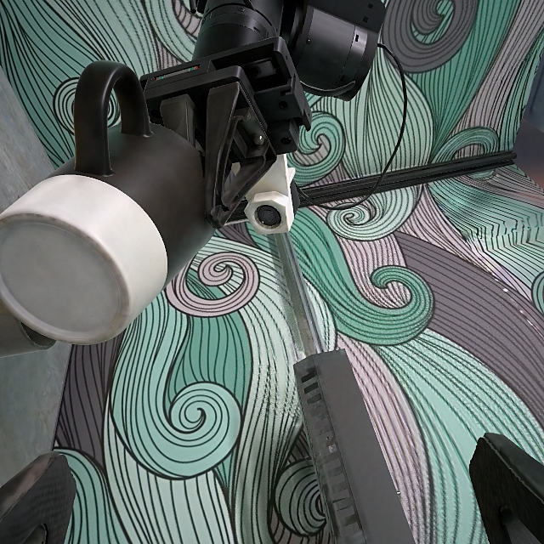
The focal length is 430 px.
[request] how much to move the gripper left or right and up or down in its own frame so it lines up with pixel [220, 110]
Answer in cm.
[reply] Left 2.4 centimeters; up 4.7 centimeters.
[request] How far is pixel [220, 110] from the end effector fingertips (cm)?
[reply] 19.7 centimeters.
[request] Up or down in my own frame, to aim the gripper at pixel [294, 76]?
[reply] Up.
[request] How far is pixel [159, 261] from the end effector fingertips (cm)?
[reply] 12.0 centimeters.
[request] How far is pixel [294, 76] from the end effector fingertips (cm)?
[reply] 23.1 centimeters.
